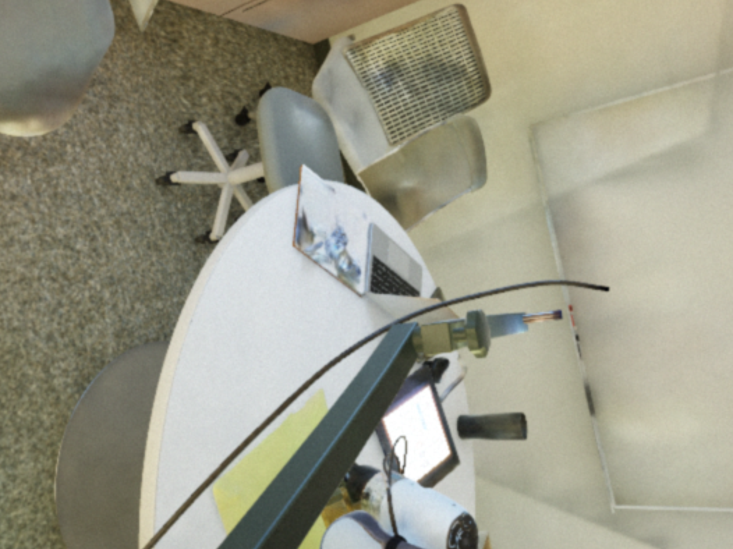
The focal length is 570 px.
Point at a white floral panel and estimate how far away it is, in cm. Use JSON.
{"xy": [336, 230], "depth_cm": 133.3}
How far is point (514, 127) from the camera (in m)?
2.56
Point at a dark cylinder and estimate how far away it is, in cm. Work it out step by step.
Location: (470, 424)
Opposite edges: (457, 426), (526, 426)
Size in the image = 526 - 457 = 69 px
Physical size ≈ 21.4 cm
Depth = focal length · physical size / size in the image = 570 · 21.4 / 69 = 176.8 cm
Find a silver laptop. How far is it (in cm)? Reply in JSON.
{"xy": [399, 271], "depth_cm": 159.6}
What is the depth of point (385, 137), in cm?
235.2
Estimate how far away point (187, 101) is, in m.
2.03
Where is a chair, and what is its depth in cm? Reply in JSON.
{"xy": [311, 127], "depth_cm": 183.7}
